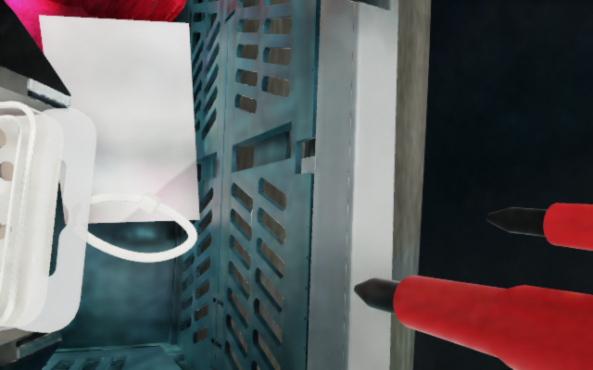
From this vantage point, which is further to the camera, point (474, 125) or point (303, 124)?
point (474, 125)

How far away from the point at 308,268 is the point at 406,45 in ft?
0.732

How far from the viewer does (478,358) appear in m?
0.239

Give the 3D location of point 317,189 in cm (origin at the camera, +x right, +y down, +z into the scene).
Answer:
(0.5, 0.1, 11.0)

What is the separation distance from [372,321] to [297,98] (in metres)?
0.056

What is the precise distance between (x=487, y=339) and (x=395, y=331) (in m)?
0.244

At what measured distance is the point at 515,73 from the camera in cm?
23.7

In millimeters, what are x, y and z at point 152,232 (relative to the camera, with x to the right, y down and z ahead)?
(-65, 22, 220)

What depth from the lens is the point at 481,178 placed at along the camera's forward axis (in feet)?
0.818

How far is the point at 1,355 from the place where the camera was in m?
0.121

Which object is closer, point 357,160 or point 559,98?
point 357,160

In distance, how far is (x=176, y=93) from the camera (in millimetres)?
194

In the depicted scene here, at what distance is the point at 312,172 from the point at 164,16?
12.4cm

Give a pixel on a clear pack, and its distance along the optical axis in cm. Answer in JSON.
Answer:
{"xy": [27, 261], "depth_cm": 13.2}

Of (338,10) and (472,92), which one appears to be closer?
(338,10)

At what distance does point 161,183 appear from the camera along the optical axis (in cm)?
19.0

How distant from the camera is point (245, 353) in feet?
0.477

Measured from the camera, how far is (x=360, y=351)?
0.095 metres
